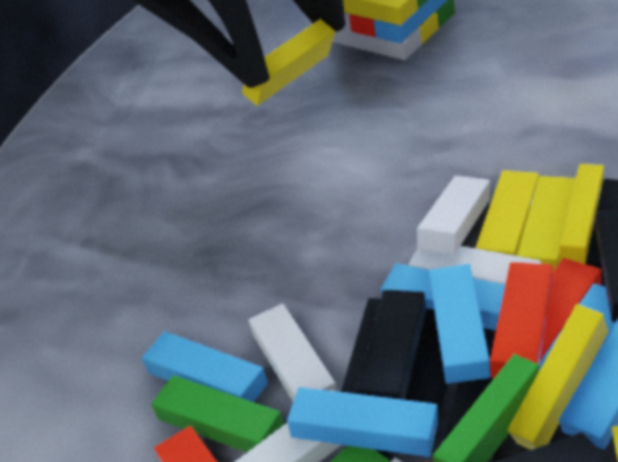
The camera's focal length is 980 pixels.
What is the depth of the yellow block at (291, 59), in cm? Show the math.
Physical size ≈ 5.4 cm
Opposite edges: (243, 94), (334, 29)
Size in the image = √((334 - 243)² + (94 - 29)²) = 112 px
Distance = focal length · physical size / size in the image = 980 · 5.4 / 112 = 47.2 cm
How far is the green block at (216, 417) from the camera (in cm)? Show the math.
Physical size ≈ 1.9 cm
Opposite edges: (209, 438), (225, 392)
Size in the image = √((225 - 209)² + (438 - 392)²) = 49 px
Distance = focal length · physical size / size in the image = 980 · 1.9 / 49 = 38.0 cm
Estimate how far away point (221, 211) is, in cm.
47.2
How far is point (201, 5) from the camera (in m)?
0.612
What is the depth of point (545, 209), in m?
0.413
